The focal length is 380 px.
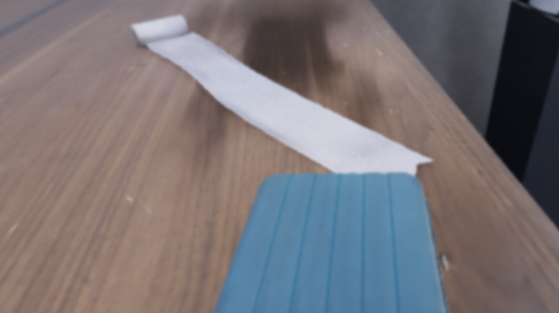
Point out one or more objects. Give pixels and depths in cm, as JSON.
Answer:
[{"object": "white bandage", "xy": [346, 155], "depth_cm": 24.3}]

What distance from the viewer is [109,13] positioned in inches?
24.33

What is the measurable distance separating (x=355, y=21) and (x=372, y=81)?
0.196 meters

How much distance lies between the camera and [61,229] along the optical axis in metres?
0.233

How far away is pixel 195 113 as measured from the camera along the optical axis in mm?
324

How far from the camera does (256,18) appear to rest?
540 millimetres

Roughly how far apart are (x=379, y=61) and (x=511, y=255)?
256 mm

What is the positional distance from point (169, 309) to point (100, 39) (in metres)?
0.421

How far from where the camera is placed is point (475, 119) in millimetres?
1125

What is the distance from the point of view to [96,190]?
0.845 ft

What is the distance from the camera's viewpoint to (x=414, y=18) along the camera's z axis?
0.957 metres

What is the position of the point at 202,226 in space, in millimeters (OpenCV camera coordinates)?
(-34, 36, 215)

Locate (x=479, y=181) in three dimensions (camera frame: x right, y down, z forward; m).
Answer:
(0.121, 0.015, 0.203)

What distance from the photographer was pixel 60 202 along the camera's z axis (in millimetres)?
254

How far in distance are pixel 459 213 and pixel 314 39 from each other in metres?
0.311
